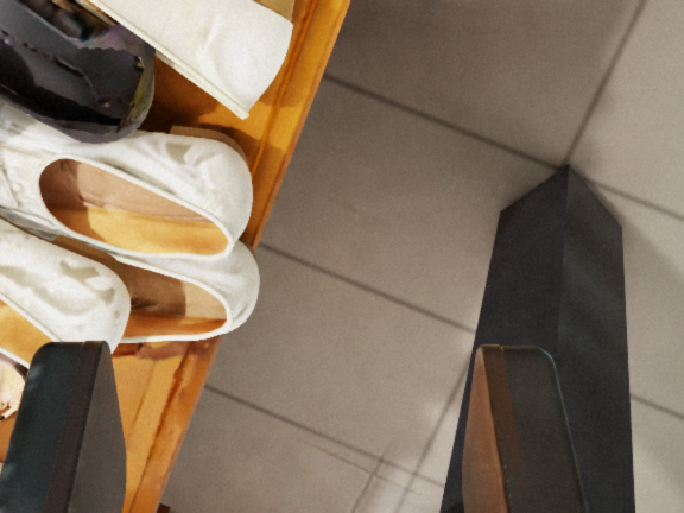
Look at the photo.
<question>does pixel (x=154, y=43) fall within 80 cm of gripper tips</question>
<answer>yep</answer>
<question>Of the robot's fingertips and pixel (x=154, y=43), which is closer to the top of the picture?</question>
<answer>pixel (x=154, y=43)</answer>
